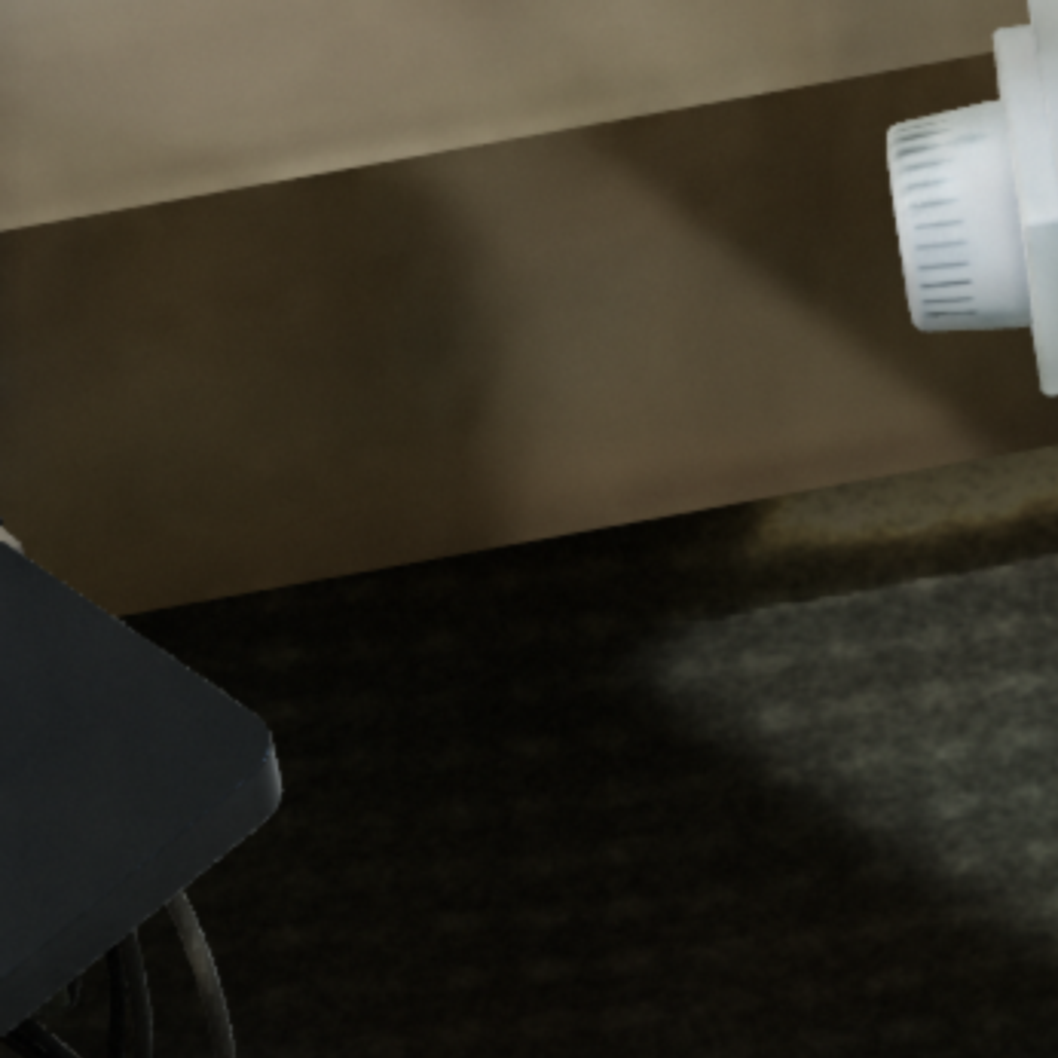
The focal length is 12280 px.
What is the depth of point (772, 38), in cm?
351.3
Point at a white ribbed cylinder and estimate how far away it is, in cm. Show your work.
Position in the image: (934, 160)
Edges: (943, 113), (974, 329)
Apparent size = √((974 - 943)² + (329 - 113)²) = 218 px
True size ≈ 6.1 cm
Distance from the camera = focal length × true size / apparent size = 12280 × 6.1 / 218 = 343.6 cm
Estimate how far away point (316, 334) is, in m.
3.934
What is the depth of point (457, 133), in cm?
351.7
